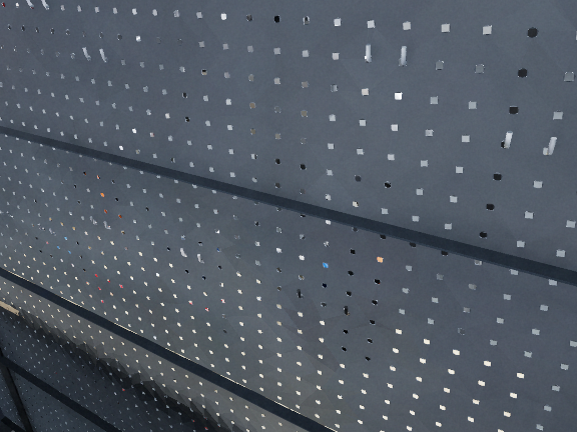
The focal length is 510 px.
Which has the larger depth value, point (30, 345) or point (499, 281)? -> Point (30, 345).
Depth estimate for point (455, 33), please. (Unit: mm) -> Roughly 358 mm.
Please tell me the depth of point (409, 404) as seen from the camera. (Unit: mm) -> Roughly 545 mm.
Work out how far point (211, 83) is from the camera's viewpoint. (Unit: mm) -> Roughly 463 mm.
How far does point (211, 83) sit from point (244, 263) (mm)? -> Roughly 199 mm.
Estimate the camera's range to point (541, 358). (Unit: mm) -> Roughly 451 mm.
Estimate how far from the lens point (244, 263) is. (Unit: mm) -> Roughly 558 mm.
